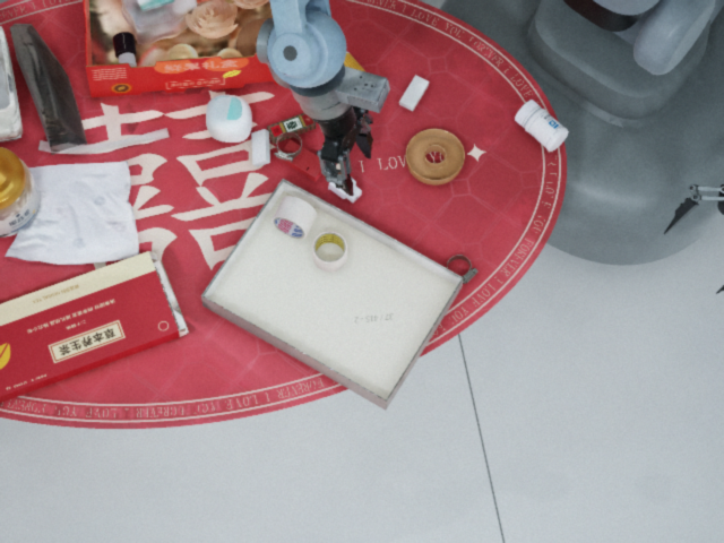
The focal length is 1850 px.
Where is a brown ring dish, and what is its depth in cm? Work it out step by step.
Pixel: (455, 148)
Edges: (404, 157), (464, 157)
Size in the image = 464 - 404 = 60 px
Actual size ≈ 8.5 cm
Distance = focal length * actual size / size in the image = 1850 * 8.5 / 60 = 262.1 cm
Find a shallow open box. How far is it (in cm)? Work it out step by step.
Pixel: (396, 292)
Edges: (240, 238), (426, 345)
Size in the image = sqrt((426 - 240)^2 + (345 - 238)^2) = 215 px
Actual size ≈ 29.7 cm
Distance = focal length * actual size / size in the image = 1850 * 29.7 / 215 = 255.6 cm
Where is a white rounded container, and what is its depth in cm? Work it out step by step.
Pixel: (230, 127)
Edges: (205, 118), (252, 118)
Size in the image = 252 - 205 = 47 px
Actual size ≈ 6.5 cm
Distance = focal length * actual size / size in the image = 1850 * 6.5 / 47 = 255.9 cm
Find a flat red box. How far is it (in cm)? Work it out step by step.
Pixel: (61, 313)
Edges: (63, 281), (95, 368)
Size in the image = sqrt((95 - 63)^2 + (368 - 281)^2) = 93 px
Actual size ≈ 12.9 cm
Distance = focal length * actual size / size in the image = 1850 * 12.9 / 93 = 256.6 cm
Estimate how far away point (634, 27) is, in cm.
263.2
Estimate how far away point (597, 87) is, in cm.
280.3
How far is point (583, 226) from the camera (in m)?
2.86
